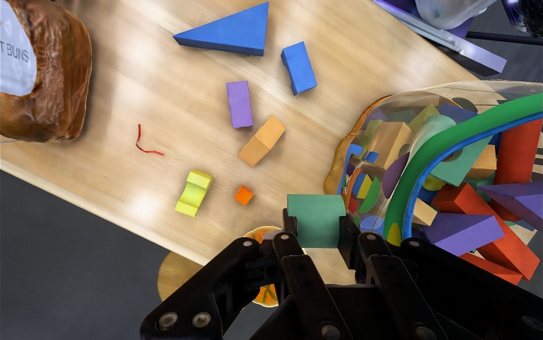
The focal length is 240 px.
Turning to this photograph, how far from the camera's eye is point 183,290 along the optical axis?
8.4 centimetres

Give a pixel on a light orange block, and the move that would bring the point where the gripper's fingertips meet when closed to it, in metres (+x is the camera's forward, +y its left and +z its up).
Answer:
[271,128], offset (0.266, 0.027, 0.109)

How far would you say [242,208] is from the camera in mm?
476

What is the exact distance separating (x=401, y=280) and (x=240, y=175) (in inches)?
15.66

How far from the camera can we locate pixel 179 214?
46.8cm

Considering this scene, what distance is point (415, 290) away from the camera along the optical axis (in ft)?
0.26

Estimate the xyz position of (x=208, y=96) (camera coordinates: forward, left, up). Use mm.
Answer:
(439, 115, 133)

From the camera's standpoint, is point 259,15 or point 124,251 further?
point 124,251

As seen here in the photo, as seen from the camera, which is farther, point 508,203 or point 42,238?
point 42,238

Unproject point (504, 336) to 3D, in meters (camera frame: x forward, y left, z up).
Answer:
(0.074, -0.072, -0.051)

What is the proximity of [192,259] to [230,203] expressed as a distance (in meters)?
0.14

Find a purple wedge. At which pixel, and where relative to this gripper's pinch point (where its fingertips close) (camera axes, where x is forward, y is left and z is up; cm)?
[514, 197], offset (9.4, -23.4, 0.5)

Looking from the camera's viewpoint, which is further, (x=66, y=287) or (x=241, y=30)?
(x=66, y=287)

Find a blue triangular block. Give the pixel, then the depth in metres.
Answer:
(223, 32), 0.390 metres

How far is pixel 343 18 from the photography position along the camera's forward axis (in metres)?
0.44

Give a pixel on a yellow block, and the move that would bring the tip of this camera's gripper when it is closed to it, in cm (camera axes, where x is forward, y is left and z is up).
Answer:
(185,205), offset (26.2, 18.0, -2.8)

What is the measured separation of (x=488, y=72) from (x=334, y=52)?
42.1cm

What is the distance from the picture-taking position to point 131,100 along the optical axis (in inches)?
16.92

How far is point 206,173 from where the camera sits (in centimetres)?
45.4

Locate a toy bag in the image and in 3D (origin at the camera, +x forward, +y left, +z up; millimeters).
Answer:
[394,174], at (289, -148, -6)

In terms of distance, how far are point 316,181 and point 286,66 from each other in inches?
8.69

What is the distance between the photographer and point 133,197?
0.46 m
